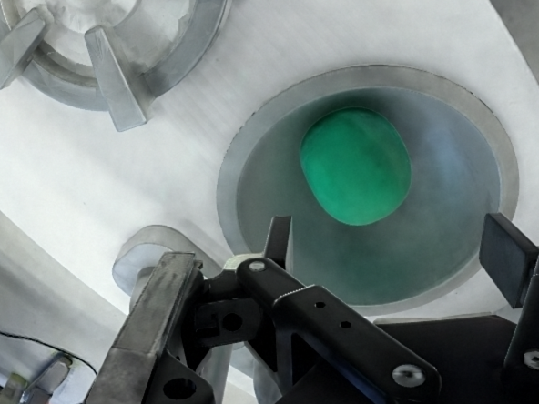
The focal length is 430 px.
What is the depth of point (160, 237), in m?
0.23
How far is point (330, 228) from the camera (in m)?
0.29
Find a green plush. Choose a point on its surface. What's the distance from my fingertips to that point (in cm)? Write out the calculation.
Where the fingertips would meet: pixel (385, 227), depth ≈ 17.0 cm
Green plush: pixel (374, 181), depth ≈ 22.1 cm
Ahead = object depth − fingertip depth = 22.1 − 17.0 = 5.1 cm
Right of the fingertips ≈ 0.3 cm
Down from the fingertips ≈ -1.7 cm
Total distance = √(ahead² + right² + down²) = √(5.1² + 0.3² + (-1.7)²) = 5.4 cm
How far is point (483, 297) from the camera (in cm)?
26.3
